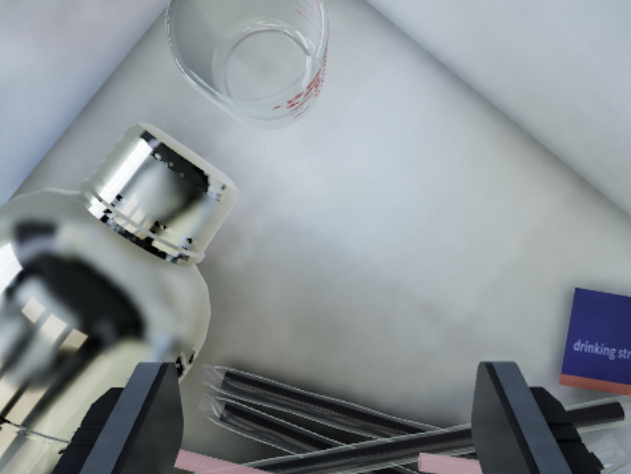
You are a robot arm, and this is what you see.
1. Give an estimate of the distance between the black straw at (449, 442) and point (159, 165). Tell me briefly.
About 0.131 metres, straight-line.
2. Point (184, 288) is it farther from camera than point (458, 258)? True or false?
False
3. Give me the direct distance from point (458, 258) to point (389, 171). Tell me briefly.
0.041 metres or so.
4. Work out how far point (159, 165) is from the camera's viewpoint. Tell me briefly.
Roughly 0.151 metres from the viewpoint.
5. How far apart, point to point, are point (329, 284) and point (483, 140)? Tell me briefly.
Somewhere around 0.077 metres.
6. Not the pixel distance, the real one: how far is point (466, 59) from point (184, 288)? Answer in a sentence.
That's roughly 0.117 metres.
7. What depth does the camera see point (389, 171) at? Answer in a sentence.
It's 0.203 metres away.
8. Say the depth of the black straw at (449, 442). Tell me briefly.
Roughly 0.191 metres from the viewpoint.
